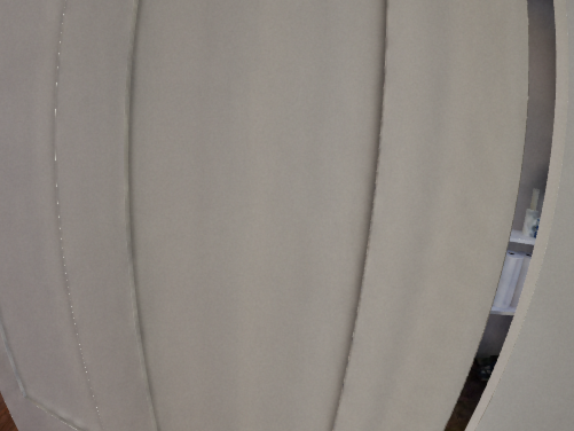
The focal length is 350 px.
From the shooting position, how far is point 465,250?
0.24 meters

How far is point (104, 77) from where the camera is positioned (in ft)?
0.93

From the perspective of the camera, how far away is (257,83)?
0.26 meters

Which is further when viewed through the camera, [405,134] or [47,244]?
[47,244]

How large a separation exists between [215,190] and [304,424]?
25.3cm

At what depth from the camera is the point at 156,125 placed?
0.943 feet

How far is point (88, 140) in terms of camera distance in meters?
0.30

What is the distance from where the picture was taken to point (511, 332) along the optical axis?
8.50 inches

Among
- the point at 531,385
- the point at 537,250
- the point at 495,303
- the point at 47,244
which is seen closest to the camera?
the point at 531,385

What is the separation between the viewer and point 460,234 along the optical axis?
241 mm

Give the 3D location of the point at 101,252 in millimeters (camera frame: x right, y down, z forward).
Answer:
(-191, 36, 323)

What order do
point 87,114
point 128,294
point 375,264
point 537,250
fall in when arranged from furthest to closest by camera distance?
point 128,294
point 87,114
point 375,264
point 537,250

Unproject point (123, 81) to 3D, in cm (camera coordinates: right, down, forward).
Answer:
(-14.7, -12.4, 27.9)

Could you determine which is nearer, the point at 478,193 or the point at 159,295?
the point at 478,193

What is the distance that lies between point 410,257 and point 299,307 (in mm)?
103

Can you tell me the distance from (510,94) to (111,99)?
0.33 meters

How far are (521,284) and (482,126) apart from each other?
5.747 feet

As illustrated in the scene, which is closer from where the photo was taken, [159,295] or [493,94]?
[493,94]

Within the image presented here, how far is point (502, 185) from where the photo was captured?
226 millimetres

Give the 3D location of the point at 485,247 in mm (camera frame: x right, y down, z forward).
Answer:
(152, 22, 238)

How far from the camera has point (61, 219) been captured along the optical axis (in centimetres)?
32.9

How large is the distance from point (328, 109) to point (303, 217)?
0.281 ft

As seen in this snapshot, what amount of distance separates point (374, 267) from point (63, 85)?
349mm
